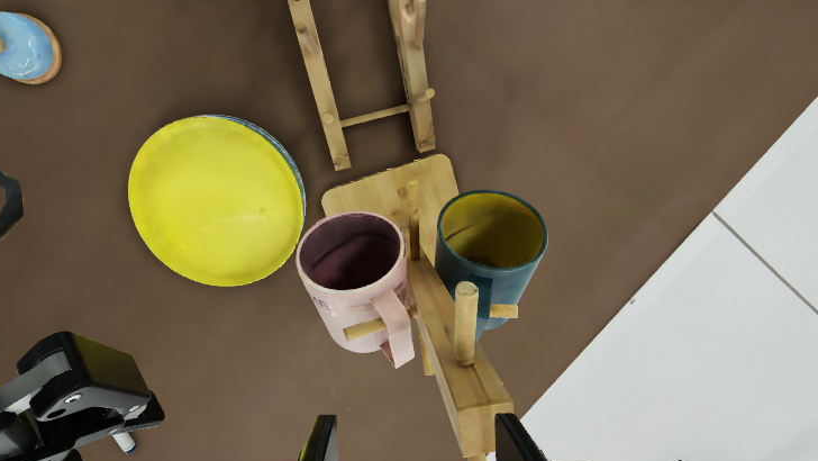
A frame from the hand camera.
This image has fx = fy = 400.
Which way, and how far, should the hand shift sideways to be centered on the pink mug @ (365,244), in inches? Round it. 1 in to the left, roughly.
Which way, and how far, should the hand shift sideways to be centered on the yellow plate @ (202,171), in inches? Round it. 8 in to the left, roughly.
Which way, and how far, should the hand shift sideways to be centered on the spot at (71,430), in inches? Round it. 6 in to the left, roughly.
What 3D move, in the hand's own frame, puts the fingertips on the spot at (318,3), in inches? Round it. Shift 3 in to the left, 13 in up and 11 in forward.
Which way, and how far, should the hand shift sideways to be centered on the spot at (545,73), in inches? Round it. 7 in to the right, roughly.
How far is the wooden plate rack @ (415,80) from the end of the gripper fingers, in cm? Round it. Close to 36 cm.
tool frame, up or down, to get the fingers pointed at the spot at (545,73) Go up.
